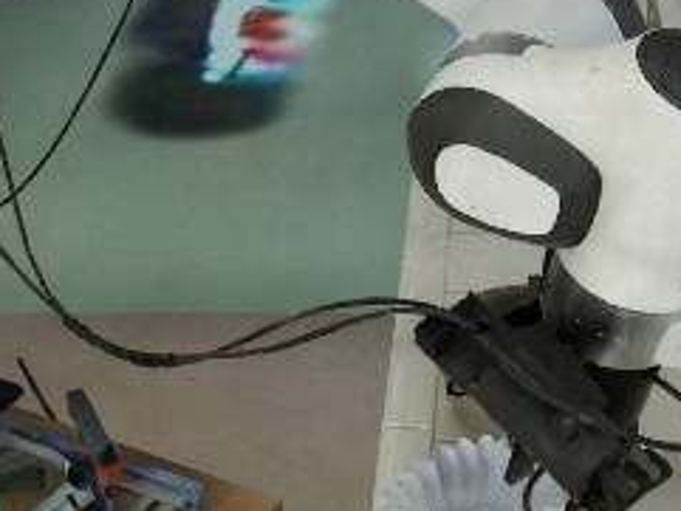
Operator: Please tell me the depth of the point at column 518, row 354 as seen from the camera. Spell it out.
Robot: seven hundred ninety-nine millimetres
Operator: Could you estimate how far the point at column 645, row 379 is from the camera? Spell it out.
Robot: eight hundred thirty-three millimetres
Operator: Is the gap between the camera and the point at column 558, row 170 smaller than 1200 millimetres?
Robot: yes
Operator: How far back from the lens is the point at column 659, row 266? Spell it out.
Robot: seven hundred fifty-eight millimetres
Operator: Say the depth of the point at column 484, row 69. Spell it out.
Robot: seven hundred fifty-two millimetres
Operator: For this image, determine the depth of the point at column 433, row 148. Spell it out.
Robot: seven hundred fifty-seven millimetres
